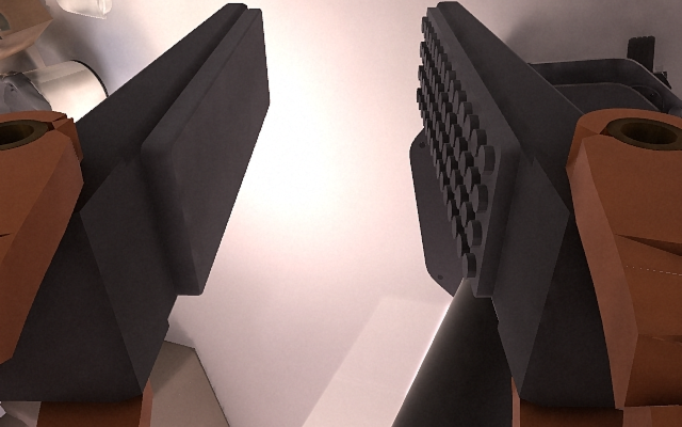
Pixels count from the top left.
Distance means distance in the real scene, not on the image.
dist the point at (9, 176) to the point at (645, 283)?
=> 0.040 metres
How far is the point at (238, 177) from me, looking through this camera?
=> 0.083 metres
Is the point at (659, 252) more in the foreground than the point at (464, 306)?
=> Yes
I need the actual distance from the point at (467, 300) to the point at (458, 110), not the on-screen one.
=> 0.674 metres
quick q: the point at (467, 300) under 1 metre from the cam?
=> Yes
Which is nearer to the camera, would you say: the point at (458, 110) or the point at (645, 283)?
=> The point at (645, 283)
